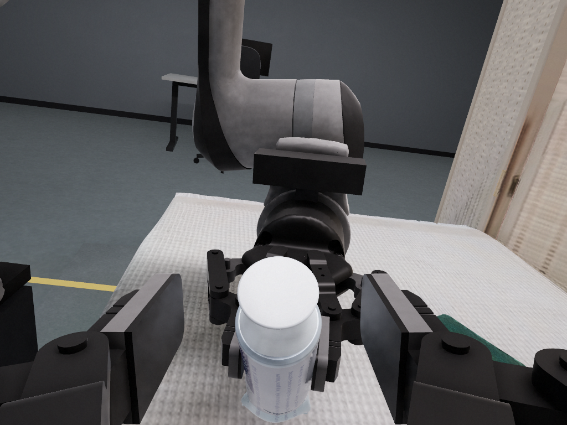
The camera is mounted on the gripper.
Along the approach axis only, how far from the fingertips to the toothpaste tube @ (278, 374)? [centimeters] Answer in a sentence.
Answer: The along-axis distance from the fingertips to the toothpaste tube @ (278, 374) works out to 3.5 centimeters.
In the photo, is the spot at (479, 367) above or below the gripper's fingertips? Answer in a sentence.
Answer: The spot at (479, 367) appears below the gripper's fingertips in the photo.
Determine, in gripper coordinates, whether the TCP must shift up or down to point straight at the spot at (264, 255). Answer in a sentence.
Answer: For pointing at the spot at (264, 255), the required vertical shift in the tool frame is down.
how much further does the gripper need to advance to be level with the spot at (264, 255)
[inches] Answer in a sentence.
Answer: Projected onto the approach axis, the distance from the fingertips to the spot at (264, 255) comes to 6.6 inches.
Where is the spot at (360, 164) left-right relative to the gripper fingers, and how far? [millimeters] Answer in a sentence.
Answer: The left-right offset of the spot at (360, 164) with respect to the end effector is 65 millimeters to the right.
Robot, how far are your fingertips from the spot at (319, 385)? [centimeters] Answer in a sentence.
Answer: The spot at (319, 385) sits 10.0 centimeters from the gripper's fingertips.
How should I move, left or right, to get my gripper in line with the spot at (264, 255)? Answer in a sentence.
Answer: From the hand's current position, the spot at (264, 255) is to the left.
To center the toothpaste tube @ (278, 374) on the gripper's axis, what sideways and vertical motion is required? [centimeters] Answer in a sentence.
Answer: Aligning the claw with the toothpaste tube @ (278, 374) in the end effector's frame takes 0.1 centimeters to the right and 4.7 centimeters down.
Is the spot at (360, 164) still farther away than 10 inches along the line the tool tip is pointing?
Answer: No.
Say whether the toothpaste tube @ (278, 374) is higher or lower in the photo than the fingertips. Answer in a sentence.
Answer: The toothpaste tube @ (278, 374) is lower in the photo.
